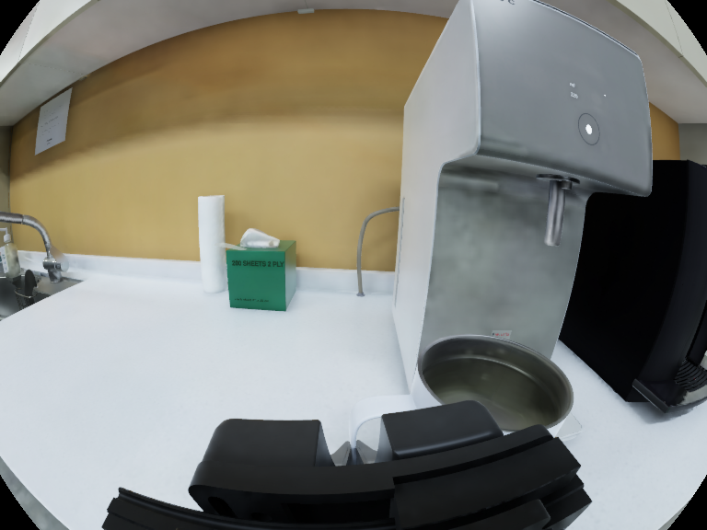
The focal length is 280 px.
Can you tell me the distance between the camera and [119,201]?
2.030 ft

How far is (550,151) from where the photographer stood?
0.448 ft

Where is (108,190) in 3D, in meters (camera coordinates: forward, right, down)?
(0.610, -0.743, -0.225)

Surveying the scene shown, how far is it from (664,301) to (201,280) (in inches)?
35.27

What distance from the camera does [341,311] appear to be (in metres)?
0.54

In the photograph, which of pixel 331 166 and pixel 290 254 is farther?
pixel 331 166

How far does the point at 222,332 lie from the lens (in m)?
0.42

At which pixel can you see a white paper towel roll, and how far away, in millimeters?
(212, 228), 545 millimeters

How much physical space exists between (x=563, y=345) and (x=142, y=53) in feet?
4.16

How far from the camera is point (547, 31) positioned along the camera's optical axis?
0.372 feet

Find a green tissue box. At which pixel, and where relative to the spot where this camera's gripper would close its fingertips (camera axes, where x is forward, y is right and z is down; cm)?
(256,276), offset (36.8, -17.9, -7.9)

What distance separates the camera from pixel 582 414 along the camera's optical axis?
0.23 metres

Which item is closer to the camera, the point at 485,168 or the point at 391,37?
the point at 485,168

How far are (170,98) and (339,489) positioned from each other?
0.84 meters

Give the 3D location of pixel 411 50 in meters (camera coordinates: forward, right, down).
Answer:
(0.510, 0.132, -0.493)

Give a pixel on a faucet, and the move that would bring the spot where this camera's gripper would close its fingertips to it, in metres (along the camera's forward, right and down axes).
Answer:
(57, 264), offset (0.396, -0.914, -0.102)

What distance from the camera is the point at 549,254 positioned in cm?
24.2

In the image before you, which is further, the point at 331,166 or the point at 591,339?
the point at 331,166

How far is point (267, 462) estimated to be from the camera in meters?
0.04

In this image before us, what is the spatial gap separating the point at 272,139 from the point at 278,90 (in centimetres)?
12.0
